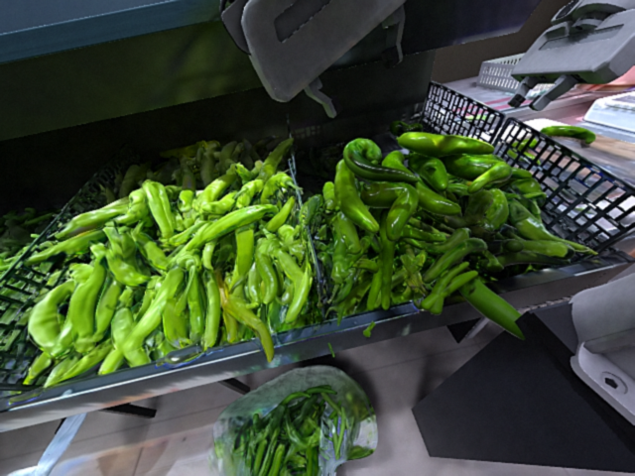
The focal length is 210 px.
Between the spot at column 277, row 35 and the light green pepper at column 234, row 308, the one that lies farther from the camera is the light green pepper at column 234, row 308.
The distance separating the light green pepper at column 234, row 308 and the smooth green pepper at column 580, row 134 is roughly 1218 millimeters.
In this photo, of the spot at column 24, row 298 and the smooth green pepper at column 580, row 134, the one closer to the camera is the spot at column 24, row 298.
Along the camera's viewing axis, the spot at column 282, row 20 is 185 millimeters out.
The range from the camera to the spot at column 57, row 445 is 624 millimeters.
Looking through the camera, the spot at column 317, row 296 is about 482 millimeters away.
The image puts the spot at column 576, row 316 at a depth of 225 millimeters.
